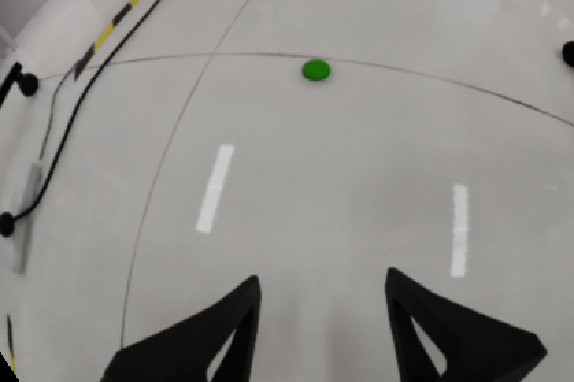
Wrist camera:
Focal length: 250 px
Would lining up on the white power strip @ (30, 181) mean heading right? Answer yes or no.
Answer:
no
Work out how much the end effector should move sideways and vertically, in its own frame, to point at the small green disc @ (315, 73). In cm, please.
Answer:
left by 0.4 cm and up by 10.3 cm
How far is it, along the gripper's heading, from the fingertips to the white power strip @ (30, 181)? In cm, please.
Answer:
9.0 cm
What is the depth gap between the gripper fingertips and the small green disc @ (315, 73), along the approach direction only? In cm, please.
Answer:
17.2 cm
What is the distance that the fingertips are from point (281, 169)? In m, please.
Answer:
0.119 m
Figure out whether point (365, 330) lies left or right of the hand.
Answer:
right
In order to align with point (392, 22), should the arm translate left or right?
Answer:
right
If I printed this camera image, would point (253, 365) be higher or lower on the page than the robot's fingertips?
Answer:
lower
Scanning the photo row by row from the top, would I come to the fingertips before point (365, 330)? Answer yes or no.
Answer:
yes
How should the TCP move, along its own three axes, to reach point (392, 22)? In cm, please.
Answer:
right by 10.1 cm, up by 18.7 cm and forward by 25.0 cm
